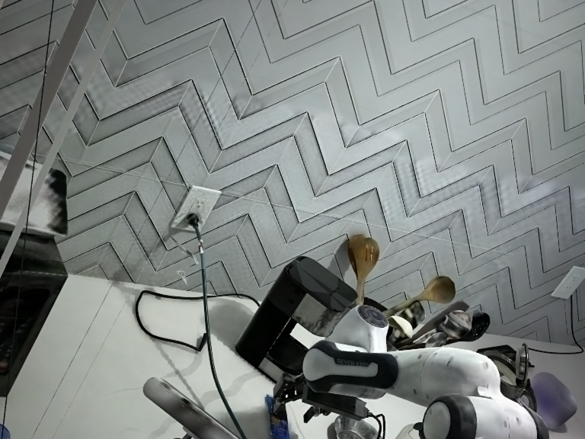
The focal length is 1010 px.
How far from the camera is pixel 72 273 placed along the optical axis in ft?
7.577

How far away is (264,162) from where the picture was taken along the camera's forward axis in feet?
7.574

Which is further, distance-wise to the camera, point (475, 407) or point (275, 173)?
point (275, 173)

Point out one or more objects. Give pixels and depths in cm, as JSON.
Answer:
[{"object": "black spoon", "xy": [477, 318], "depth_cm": 243.9}, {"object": "dark cable", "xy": [233, 418], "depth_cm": 210.8}, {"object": "large steel spoon", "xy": [458, 323], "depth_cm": 244.6}, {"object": "socket", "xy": [200, 195], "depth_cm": 229.2}, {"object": "slotted wooden spoon", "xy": [359, 254], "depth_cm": 253.3}, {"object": "round wooden spoon", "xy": [439, 286], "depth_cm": 254.1}]

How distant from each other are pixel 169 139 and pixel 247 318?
564 mm

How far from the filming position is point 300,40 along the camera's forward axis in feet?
6.987

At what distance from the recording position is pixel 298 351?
7.956ft

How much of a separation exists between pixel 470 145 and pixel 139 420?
42.15 inches

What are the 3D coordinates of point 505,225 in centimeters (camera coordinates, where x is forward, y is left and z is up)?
(277.3, -58.3, -1.6)

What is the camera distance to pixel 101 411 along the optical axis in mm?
2005

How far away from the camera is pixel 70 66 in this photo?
1968 millimetres

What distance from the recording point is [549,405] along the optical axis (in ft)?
9.070

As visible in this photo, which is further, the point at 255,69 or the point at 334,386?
the point at 255,69

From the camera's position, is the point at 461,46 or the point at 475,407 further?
the point at 461,46

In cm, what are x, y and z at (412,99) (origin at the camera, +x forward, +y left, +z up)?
(235.2, -27.9, 27.9)

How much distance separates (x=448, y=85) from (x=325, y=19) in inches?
15.71

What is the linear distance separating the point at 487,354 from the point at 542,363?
27.89 inches

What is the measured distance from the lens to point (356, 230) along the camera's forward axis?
8.418 ft
